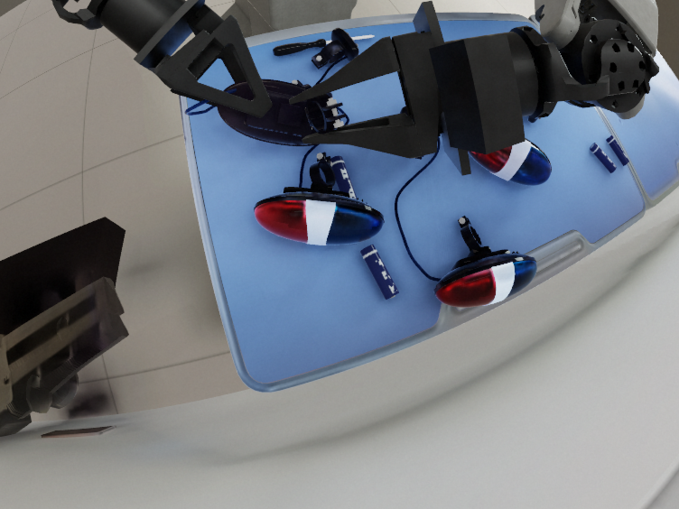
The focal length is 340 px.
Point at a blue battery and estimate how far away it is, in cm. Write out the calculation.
Position in the image: (386, 285)
Endpoints: (366, 247), (393, 297)
Span in pixels = √((393 − 366)² + (297 − 247)²) = 57 px
Physical span ≈ 5.0 cm
Distance = focal length × physical span / span in pixels = 340 × 5.0 / 57 = 29.8 cm
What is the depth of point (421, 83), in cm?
17.0
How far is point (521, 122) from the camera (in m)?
0.109
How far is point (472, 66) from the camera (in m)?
0.099
